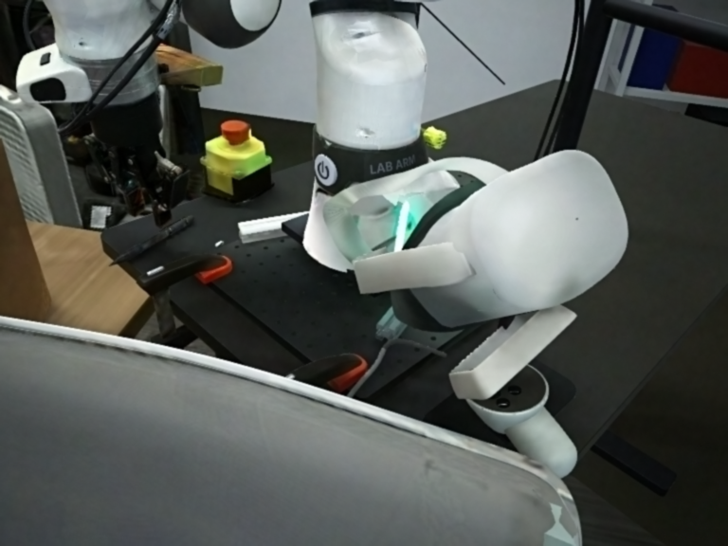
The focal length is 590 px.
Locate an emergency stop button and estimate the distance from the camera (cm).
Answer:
(230, 157), 81.7 cm

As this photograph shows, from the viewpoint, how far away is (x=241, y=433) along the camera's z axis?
0.959 ft

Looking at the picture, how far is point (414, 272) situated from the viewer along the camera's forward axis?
0.437 m

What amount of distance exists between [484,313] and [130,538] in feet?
0.865

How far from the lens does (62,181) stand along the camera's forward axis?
2.176 m

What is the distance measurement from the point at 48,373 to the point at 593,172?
0.398 meters

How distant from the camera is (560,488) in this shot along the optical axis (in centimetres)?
28.5

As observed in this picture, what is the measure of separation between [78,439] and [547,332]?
30.3cm

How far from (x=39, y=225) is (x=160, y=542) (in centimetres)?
92.0

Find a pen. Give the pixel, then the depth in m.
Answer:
[161,235], 0.755 m

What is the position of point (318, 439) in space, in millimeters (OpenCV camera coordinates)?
(-22, 80, 285)

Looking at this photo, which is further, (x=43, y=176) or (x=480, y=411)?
(x=43, y=176)

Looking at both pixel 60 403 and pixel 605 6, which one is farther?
pixel 605 6

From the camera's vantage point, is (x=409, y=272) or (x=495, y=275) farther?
(x=409, y=272)

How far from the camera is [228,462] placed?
0.293m

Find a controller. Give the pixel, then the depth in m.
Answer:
(522, 413), 0.446 m

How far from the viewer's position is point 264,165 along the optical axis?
86.3cm

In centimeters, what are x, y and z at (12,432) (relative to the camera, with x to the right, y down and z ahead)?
(-18.7, 8.5, 31.5)

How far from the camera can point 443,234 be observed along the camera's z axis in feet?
1.400

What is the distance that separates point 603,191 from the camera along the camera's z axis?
462 millimetres
